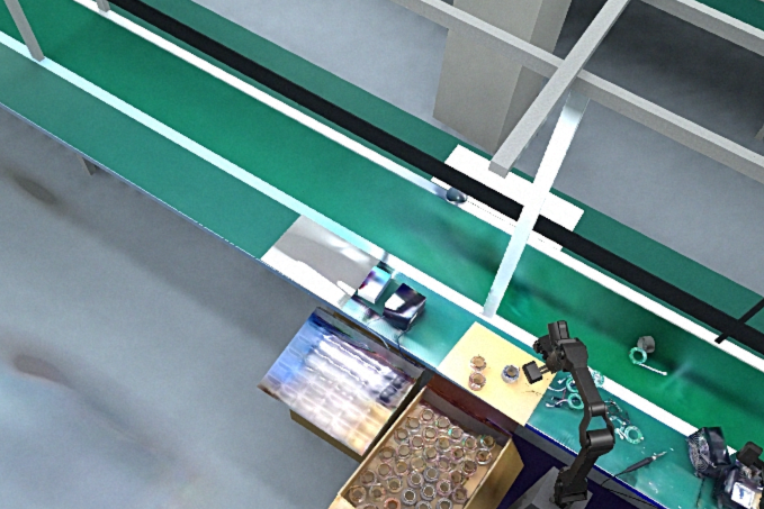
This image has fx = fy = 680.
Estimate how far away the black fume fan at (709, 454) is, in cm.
211.6
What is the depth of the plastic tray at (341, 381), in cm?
243.2
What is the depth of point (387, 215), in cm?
251.1
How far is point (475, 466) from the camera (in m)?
2.318
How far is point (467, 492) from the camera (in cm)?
227.0
